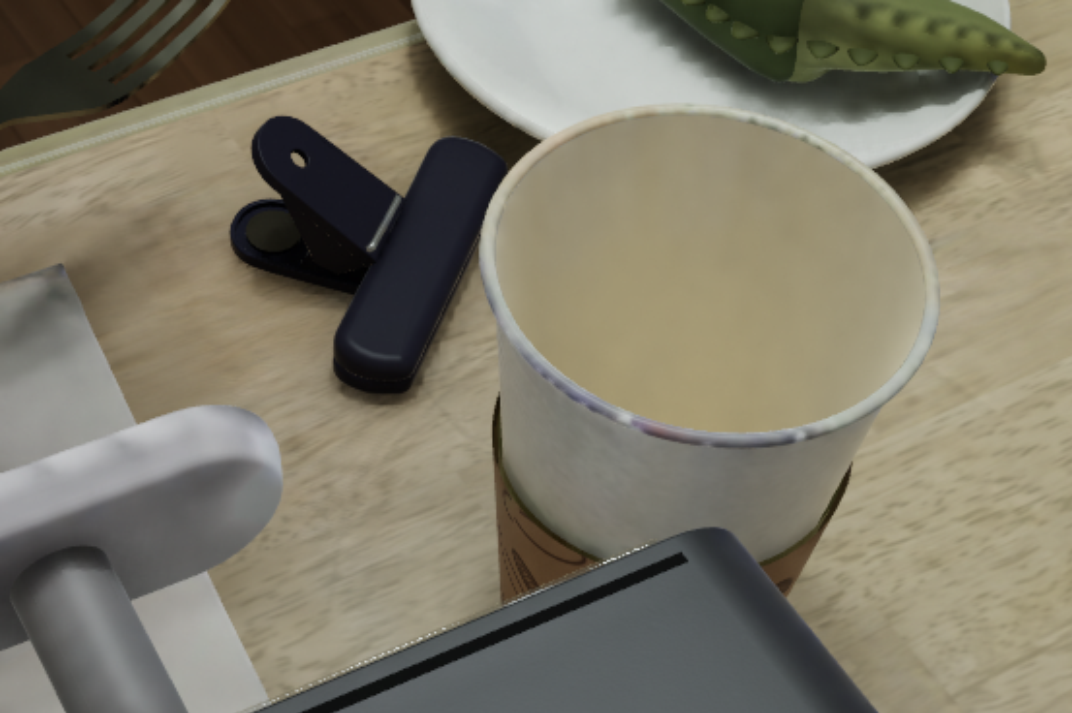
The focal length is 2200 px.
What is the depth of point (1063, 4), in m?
0.666
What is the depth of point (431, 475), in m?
0.524
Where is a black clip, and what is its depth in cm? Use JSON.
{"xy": [390, 332], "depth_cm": 53.8}
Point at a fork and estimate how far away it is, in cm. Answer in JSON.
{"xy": [45, 80], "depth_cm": 51.8}
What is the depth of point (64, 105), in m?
0.512
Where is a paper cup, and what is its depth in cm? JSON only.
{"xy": [673, 326], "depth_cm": 48.1}
